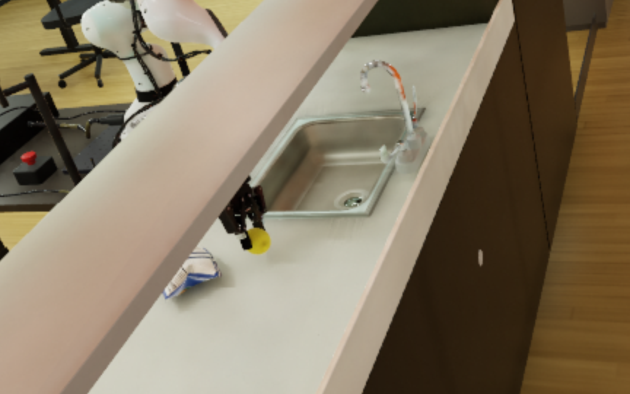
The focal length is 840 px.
Tell me the distance between the camera and the faucet spout near (365, 70). (in m)

1.84 metres

Looking at this photo, what's the depth of the spot at pixel (445, 44) (m)?

2.42 metres

What is the depth value of the spot at pixel (393, 234) (m)?

1.48 metres

Looking at this photo, is the spot at pixel (285, 385) or the spot at pixel (461, 66) farther from where the picture was taken?

the spot at pixel (461, 66)

Which is at less depth: the spot at pixel (496, 0) or the spot at pixel (290, 259)?

the spot at pixel (290, 259)

Tell me if the spot at pixel (152, 155) is beyond 3 metres from the camera. (Y/N)

N

